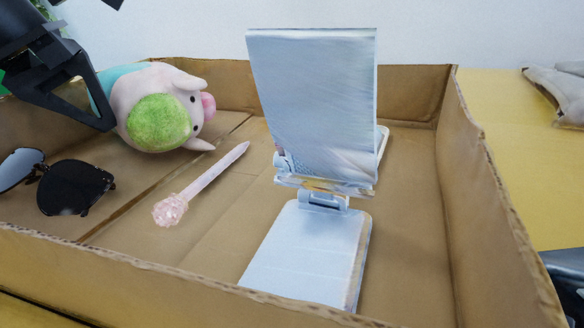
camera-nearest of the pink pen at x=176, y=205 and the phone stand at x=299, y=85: The phone stand.
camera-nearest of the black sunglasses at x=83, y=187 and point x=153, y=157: The black sunglasses at x=83, y=187.
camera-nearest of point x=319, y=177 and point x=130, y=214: Point x=319, y=177.
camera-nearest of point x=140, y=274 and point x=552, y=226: Point x=140, y=274.
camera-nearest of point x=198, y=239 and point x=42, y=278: Point x=42, y=278.
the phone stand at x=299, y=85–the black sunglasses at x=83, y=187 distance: 0.224 metres.
